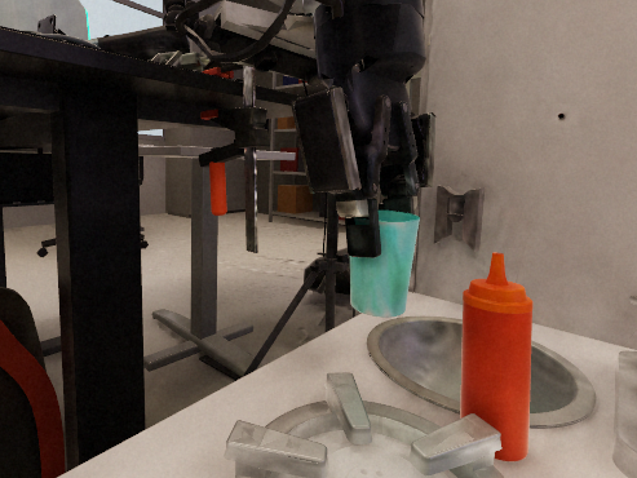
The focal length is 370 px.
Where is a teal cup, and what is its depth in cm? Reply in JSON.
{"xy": [368, 293], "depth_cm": 25.2}
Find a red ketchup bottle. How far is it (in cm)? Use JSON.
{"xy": [483, 345], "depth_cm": 20.5}
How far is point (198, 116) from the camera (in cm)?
50.9
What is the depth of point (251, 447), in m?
0.175
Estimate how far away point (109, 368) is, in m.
0.432
